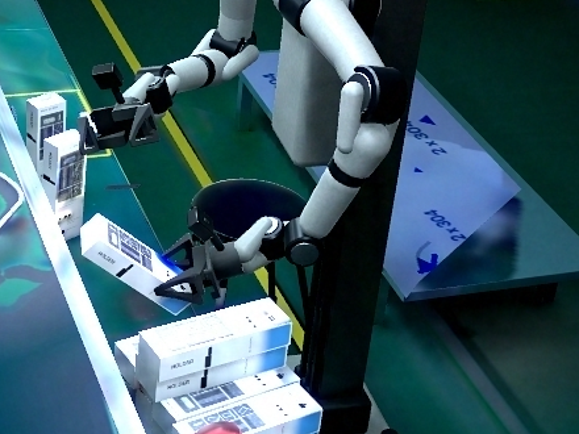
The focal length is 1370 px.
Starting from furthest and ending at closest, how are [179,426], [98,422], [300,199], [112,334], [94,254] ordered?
1. [300,199]
2. [112,334]
3. [94,254]
4. [179,426]
5. [98,422]

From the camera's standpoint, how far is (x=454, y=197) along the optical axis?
12.590ft

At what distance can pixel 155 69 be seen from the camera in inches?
97.44

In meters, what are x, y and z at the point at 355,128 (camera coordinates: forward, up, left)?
(2.071, 0.134, -0.100)

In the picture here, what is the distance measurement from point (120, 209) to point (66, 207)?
6.95 inches

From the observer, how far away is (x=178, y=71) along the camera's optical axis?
8.294 ft

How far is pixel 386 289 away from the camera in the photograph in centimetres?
360.5

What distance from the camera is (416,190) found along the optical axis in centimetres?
385.3

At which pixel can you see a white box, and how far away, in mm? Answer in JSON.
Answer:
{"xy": [116, 247], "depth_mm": 2153}

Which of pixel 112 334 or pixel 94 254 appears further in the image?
pixel 112 334

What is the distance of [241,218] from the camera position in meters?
3.217

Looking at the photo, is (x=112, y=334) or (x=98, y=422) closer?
(x=98, y=422)

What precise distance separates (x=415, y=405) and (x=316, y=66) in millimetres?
1231

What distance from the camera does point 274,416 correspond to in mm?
1880

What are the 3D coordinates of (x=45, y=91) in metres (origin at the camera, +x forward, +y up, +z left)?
(3.087, 0.284, 0.551)

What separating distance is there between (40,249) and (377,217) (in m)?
0.943

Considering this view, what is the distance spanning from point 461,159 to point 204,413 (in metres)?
2.286

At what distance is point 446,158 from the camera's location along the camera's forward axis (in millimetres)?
4032
